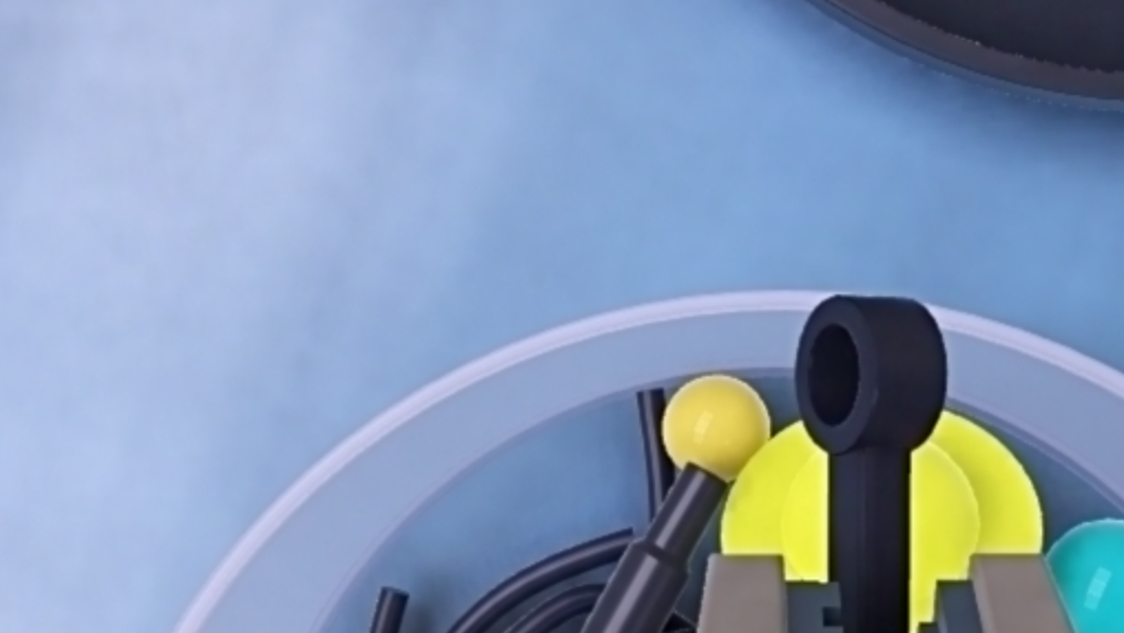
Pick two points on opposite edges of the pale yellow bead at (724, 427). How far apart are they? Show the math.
True span ≈ 1.1 cm
Opposite edges: (666, 413), (767, 438)
Span in the image = √((767 − 666)² + (438 − 413)²) = 104 px
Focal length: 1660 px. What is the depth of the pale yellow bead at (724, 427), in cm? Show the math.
Distance = focal length × true span ÷ span in the image = 1660 × 1.1 ÷ 104 = 17.6 cm
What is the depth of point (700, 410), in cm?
16.8
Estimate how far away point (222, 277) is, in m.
0.18
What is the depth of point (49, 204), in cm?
18.0
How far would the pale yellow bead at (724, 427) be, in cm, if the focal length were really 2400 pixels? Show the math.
Distance = focal length × true span ÷ span in the image = 2400 × 1.1 ÷ 104 = 25.4 cm
